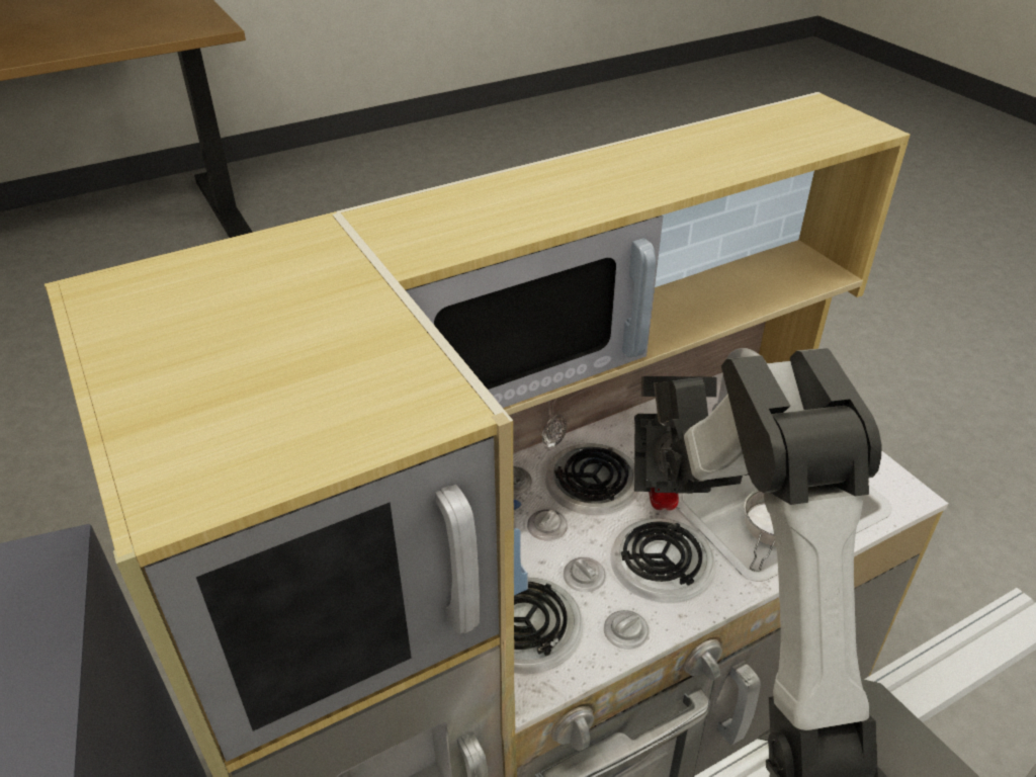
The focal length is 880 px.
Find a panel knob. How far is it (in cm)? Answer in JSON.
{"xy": [573, 735], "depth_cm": 102.3}
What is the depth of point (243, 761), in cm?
76.4
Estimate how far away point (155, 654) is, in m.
1.751
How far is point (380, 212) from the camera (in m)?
0.940
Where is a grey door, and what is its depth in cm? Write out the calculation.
Position in the image: (257, 672)
Edge pixels: (185, 664), (496, 532)
Apparent size = √((496 − 185)² + (664 − 532)²) = 338 px
Real size ≈ 26.3 cm
Distance = focal length × real size / apparent size = 880 × 26.3 / 338 = 68.5 cm
